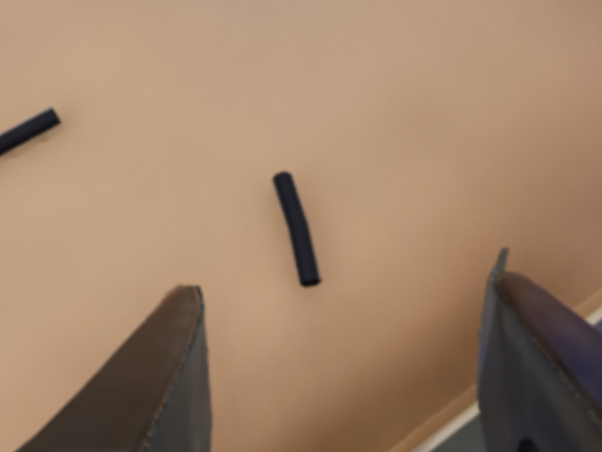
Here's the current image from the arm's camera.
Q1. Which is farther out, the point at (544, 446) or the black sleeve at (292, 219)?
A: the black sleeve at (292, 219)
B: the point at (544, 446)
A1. A: the black sleeve at (292, 219)

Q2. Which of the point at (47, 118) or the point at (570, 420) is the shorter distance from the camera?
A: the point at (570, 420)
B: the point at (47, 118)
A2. A: the point at (570, 420)

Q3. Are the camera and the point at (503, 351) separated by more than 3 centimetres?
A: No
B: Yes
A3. B: Yes

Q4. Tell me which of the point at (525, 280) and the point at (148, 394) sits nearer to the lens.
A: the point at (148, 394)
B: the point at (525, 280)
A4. A: the point at (148, 394)

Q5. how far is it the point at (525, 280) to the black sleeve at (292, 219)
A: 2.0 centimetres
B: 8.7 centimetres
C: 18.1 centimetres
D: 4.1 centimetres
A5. D: 4.1 centimetres

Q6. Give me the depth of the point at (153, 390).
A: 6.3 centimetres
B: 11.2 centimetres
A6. A: 6.3 centimetres

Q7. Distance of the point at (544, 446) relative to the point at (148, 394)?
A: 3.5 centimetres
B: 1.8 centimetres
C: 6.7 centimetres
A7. A: 3.5 centimetres

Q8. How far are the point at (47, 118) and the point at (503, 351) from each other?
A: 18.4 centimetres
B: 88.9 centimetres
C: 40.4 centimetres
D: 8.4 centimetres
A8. D: 8.4 centimetres

